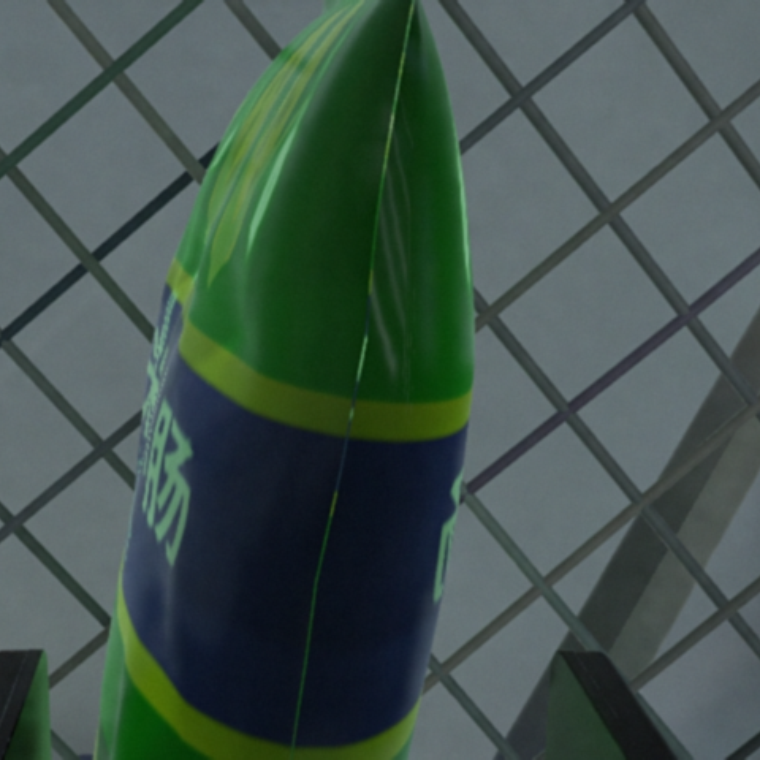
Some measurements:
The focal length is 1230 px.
Input: Looking at the image, does the spot at pixel <695, 94> sit to the right of the end effector?
Output: yes
Input: To point directly at the spot at pixel <695, 94>, which way does the arm need to shift in the wrist camera view, upward or downward?
Output: up
Input: How far from the camera would you say the spot at pixel <695, 94> is? [mm] Digits only.
Output: 227
